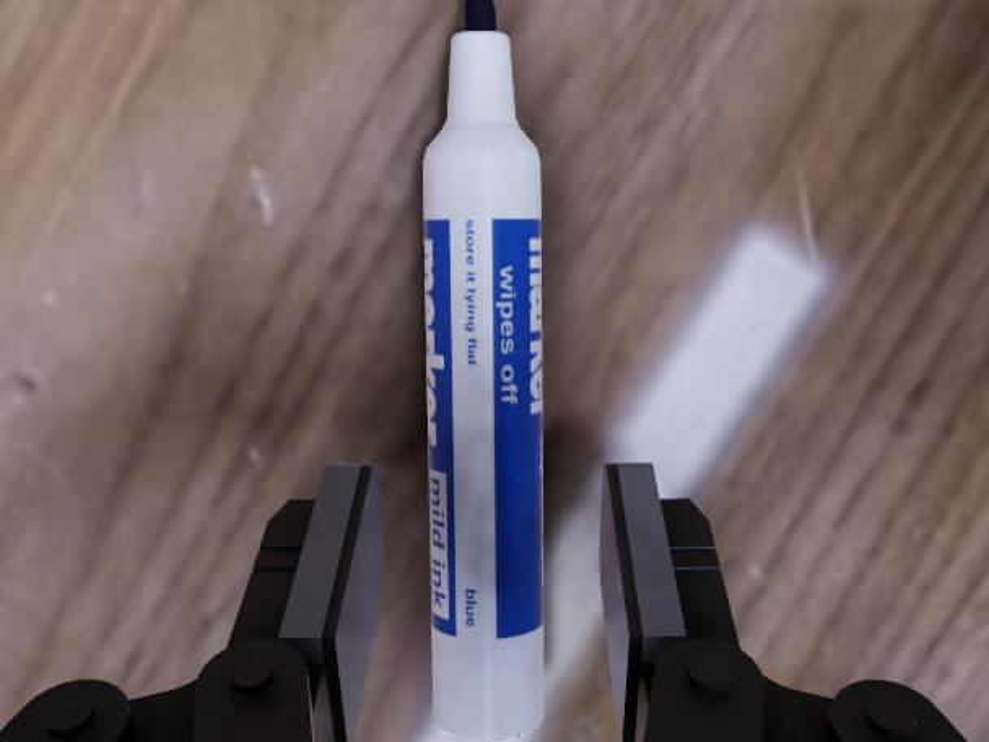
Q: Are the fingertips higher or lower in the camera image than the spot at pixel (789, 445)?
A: Lower.
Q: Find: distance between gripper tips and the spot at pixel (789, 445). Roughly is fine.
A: Around 0.06 m.
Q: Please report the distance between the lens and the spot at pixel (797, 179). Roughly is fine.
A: Around 0.19 m.
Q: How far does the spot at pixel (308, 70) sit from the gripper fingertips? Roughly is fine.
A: Around 0.08 m.
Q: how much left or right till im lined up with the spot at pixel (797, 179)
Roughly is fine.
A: Right by 0.05 m.
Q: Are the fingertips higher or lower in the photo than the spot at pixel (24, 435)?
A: Lower.
